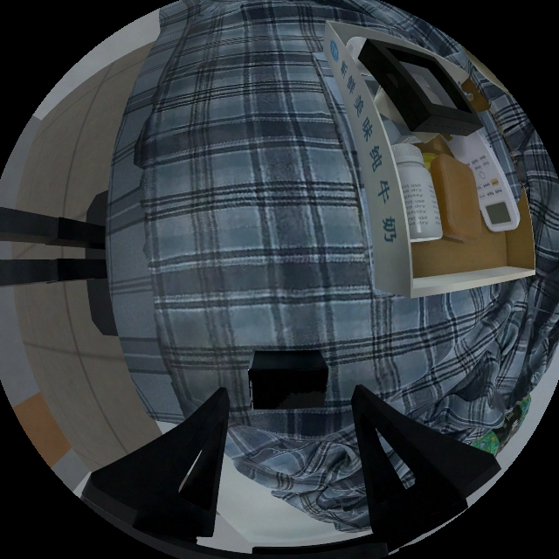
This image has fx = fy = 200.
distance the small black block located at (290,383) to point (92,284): 36.8 inches
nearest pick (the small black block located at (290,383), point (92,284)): the small black block located at (290,383)
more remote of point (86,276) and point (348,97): point (86,276)
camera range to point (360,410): 3.1 inches
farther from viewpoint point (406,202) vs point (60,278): point (60,278)
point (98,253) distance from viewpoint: 23.4 inches
